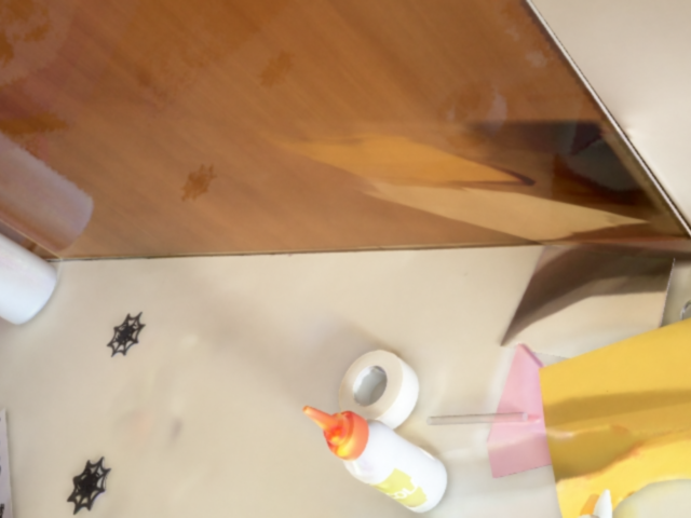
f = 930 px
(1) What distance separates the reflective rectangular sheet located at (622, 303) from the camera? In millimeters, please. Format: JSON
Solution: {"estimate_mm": 705}
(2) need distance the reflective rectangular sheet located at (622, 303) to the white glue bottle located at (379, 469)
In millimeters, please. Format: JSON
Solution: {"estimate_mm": 224}
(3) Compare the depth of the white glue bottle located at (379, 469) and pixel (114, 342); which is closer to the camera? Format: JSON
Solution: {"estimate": "white glue bottle located at (379, 469)"}
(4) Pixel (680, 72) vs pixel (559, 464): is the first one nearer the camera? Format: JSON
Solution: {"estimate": true}
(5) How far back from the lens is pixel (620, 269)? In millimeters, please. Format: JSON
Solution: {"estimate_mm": 723}
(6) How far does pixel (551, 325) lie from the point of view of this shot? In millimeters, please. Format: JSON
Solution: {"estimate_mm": 740}
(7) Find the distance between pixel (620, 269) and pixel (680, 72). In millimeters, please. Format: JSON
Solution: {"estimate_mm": 224}
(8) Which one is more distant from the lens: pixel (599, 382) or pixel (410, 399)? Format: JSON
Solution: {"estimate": "pixel (410, 399)"}
